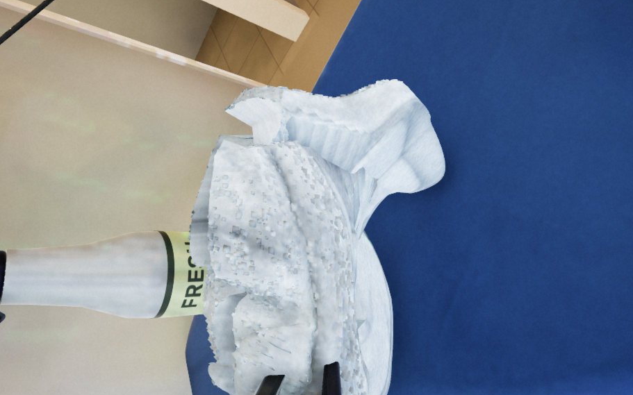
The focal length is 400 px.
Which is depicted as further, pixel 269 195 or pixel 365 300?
pixel 365 300

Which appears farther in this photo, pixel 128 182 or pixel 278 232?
pixel 128 182

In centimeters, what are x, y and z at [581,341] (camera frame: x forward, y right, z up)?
(17.7, 11.8, -6.4)

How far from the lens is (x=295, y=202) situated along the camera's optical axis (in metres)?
0.128

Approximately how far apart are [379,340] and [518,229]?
92 millimetres

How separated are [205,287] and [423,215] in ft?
0.469

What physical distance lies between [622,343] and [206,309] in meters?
0.170

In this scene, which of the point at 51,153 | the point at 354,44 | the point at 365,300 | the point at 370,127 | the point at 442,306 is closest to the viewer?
the point at 370,127

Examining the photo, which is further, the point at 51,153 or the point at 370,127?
the point at 51,153

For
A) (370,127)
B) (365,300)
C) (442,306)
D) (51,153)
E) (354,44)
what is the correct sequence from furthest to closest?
(51,153) → (354,44) → (442,306) → (365,300) → (370,127)

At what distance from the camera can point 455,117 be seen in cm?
23.6

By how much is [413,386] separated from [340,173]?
5.88 inches

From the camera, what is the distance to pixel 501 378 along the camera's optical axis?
0.201 metres

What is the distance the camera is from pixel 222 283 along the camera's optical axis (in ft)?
0.491

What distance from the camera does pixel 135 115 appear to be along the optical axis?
0.726m

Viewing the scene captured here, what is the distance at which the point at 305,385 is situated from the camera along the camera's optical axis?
0.394 feet

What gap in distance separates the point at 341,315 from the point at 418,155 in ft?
0.333

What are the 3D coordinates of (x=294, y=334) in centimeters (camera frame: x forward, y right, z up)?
(12.1, -0.7, -4.2)

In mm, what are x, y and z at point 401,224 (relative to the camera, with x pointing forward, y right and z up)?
(258, 55, -18)

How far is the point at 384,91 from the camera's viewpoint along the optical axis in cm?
16.6

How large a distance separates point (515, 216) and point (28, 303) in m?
0.283

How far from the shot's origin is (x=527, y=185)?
20.2cm

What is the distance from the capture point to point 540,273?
0.193 m
